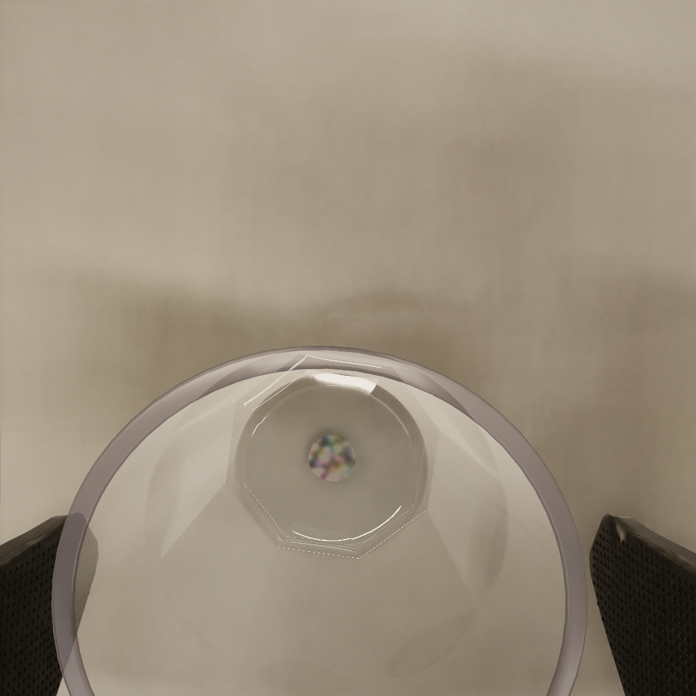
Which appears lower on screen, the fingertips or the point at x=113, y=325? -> the fingertips
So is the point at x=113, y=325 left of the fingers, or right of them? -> left
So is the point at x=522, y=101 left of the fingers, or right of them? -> right
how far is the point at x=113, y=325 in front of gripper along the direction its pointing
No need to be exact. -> 5cm
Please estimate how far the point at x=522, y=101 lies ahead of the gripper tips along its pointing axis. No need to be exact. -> 8cm
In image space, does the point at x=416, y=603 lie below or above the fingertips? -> below
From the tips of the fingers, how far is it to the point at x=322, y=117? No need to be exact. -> 8cm
